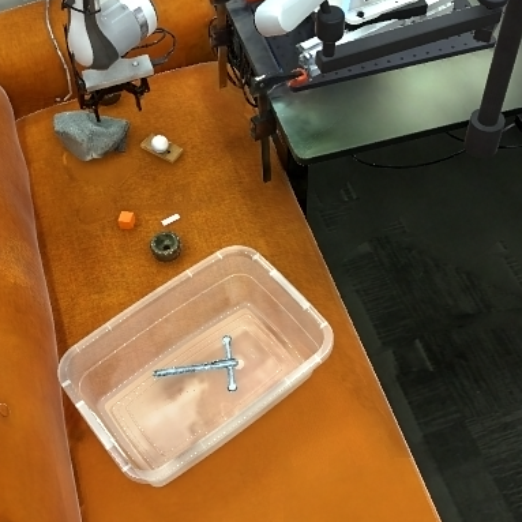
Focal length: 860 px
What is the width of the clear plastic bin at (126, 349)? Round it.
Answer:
0.4 metres
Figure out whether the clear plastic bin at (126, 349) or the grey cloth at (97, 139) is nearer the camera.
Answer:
the clear plastic bin
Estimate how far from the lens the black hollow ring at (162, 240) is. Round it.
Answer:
1.7 metres
